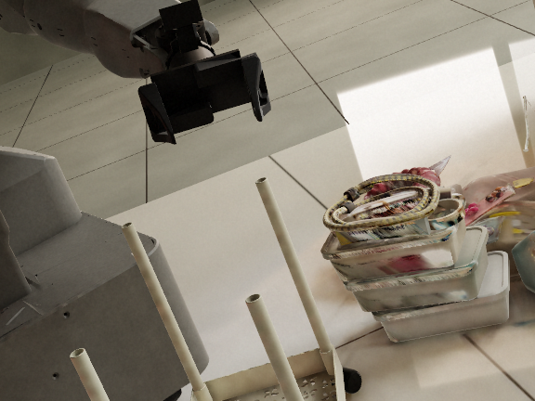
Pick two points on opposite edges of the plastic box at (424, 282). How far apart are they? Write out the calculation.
Physical size: about 17.8 cm
Opposite edges: (362, 310), (487, 255)
Apparent size = sqrt((487 - 362)^2 + (310 - 255)^2) = 137 px
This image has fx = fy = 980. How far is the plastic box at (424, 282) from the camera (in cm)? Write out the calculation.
Distance = focal length * physical size / apparent size = 980 * 17.8 / 137 = 127.3 cm
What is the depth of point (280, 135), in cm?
235.8
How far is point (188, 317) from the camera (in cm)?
132.0
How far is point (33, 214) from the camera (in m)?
1.470
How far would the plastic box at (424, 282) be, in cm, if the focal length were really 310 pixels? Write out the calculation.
Distance = focal length * physical size / apparent size = 310 * 17.8 / 137 = 40.3 cm
